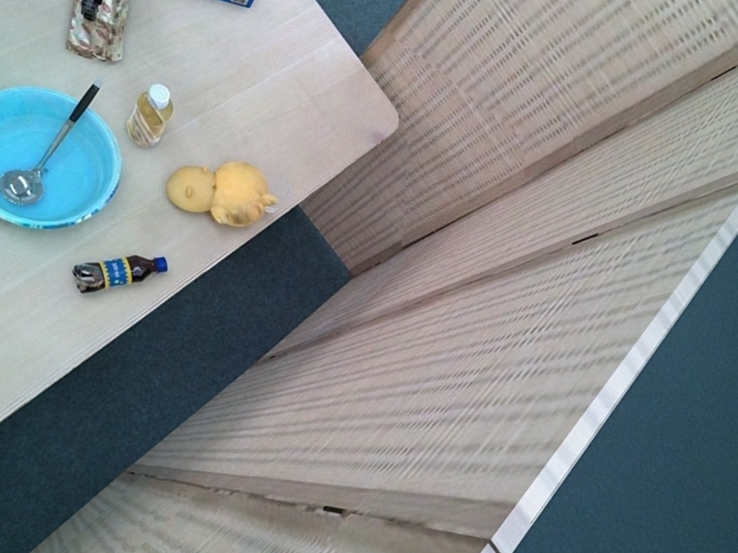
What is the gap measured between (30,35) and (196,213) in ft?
1.51

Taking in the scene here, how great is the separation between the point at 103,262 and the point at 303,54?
70.7 centimetres

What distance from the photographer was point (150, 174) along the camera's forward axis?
135.0 cm

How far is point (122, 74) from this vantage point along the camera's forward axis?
1372 millimetres

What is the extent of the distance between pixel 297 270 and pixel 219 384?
469 millimetres

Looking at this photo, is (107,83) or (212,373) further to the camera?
(212,373)

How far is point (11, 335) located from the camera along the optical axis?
1173 millimetres

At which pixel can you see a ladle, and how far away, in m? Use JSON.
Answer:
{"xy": [95, 86], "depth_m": 1.220}

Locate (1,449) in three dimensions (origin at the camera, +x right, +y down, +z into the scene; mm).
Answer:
(-978, 461, 1768)

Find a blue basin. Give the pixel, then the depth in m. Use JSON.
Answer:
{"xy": [71, 178], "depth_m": 1.249}

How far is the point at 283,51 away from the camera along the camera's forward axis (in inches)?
61.39

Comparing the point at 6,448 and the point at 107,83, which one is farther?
the point at 6,448

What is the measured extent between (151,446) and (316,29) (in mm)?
1260

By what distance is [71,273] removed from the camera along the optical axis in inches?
48.81

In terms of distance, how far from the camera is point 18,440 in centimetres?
178.9

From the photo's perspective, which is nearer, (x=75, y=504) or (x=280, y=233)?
(x=75, y=504)

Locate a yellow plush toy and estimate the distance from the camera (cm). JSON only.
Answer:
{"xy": [242, 202], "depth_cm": 131.2}

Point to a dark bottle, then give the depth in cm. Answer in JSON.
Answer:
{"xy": [86, 272], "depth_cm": 120.0}

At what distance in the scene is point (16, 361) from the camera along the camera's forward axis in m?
1.17

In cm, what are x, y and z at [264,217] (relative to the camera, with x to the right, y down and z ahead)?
(-23.0, -12.9, 144.1)

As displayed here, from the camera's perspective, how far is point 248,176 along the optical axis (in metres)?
1.33
